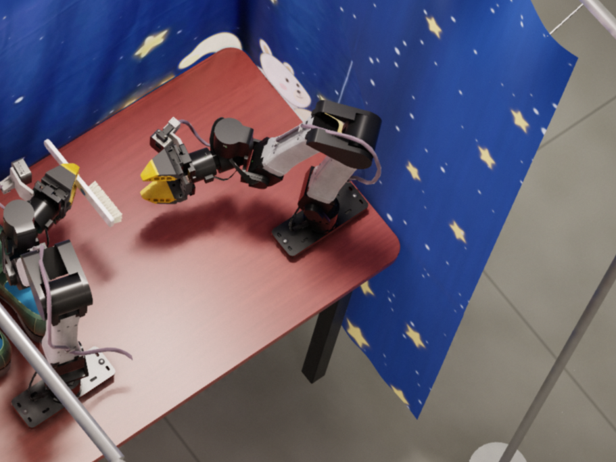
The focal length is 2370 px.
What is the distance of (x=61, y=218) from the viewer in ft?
14.704

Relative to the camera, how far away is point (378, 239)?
4.719m

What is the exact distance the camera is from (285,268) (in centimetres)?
466.8

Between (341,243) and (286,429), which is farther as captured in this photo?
(286,429)

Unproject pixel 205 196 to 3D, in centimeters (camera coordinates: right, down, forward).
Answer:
(-20.5, -6.9, 471.5)

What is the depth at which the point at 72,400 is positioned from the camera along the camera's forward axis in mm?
3349

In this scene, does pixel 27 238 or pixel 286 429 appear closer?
pixel 27 238

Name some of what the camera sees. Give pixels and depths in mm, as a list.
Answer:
- white shoe brush (105,204): 4461 mm

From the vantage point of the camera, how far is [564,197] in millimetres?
5646

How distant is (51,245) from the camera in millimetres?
4631

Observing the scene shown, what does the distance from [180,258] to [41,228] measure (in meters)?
0.339

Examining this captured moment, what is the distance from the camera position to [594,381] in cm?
545.4

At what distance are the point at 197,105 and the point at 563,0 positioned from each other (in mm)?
1415

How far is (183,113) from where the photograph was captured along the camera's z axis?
4787 millimetres

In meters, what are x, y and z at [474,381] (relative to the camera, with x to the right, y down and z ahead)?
(0.380, 0.343, 5.419)

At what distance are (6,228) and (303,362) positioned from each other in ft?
3.802

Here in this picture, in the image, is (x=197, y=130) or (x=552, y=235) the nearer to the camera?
(x=197, y=130)

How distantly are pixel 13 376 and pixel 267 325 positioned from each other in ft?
1.648
